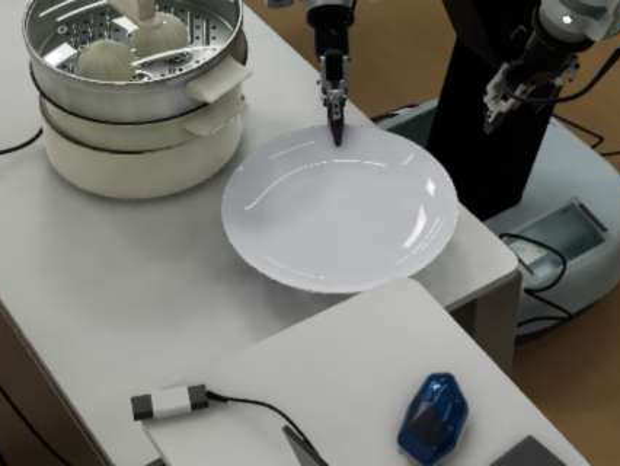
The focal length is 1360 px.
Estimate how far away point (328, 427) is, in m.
1.348
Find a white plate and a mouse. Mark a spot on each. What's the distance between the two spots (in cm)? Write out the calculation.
White plate: at (336, 207), depth ≈ 180.3 cm
Mouse: at (434, 404), depth ≈ 132.9 cm
Gap across the image ≈ 22.5 cm
Depth gap = 180.3 − 132.9 = 47.4 cm
Total distance = √(gap across the image² + depth gap²) = √(22.5² + 47.4²) = 52.5 cm
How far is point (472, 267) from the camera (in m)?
1.794
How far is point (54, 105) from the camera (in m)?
1.800
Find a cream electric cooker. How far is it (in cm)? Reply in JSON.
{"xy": [106, 136], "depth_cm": 180.6}
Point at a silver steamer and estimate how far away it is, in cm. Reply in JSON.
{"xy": [124, 104], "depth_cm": 175.4}
